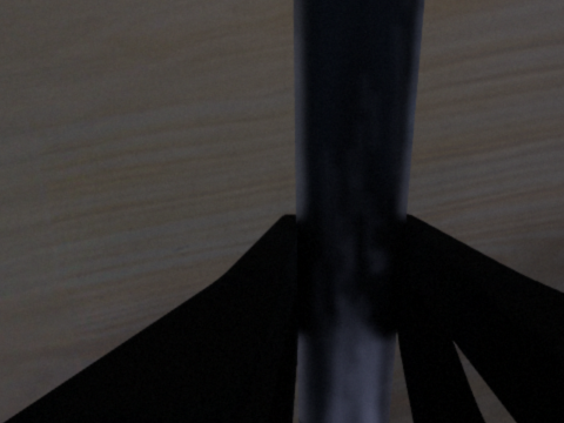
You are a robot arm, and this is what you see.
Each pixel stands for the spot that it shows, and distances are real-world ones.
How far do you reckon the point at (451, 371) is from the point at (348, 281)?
2.1 cm.
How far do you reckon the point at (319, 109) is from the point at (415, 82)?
1.5 cm.
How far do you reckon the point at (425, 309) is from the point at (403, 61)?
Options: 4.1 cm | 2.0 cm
4.1 cm
